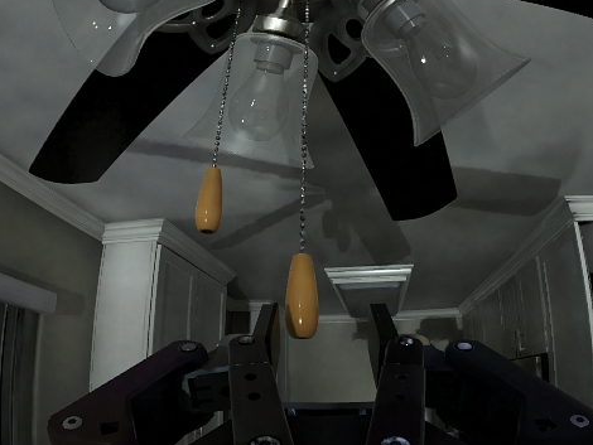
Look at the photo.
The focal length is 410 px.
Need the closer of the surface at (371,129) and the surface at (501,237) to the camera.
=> the surface at (371,129)
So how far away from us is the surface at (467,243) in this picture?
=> approximately 192 centimeters
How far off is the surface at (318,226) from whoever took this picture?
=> approximately 174 centimeters
